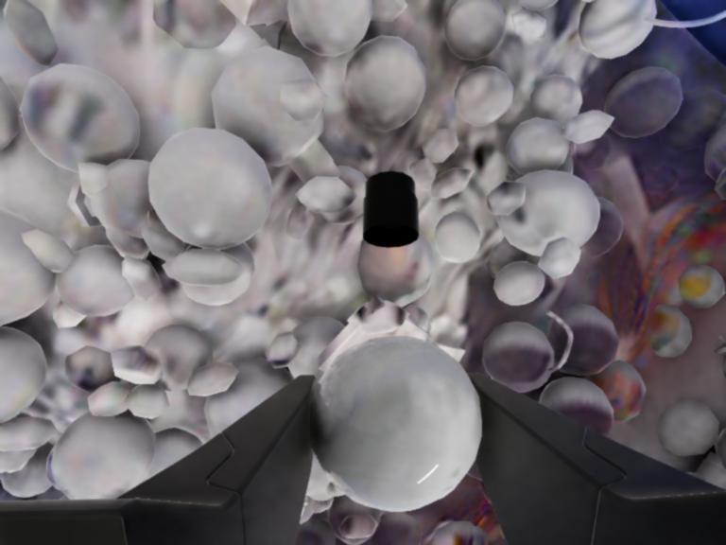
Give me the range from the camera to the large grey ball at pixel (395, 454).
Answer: about 76 mm
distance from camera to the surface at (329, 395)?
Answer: about 85 mm
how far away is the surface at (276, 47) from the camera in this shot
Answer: about 134 mm
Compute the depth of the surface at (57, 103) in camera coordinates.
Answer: about 106 mm
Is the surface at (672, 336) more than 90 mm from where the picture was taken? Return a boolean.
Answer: true
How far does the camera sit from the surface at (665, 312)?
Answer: about 213 mm
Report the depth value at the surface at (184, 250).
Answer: about 140 mm
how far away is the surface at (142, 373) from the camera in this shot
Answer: about 122 mm
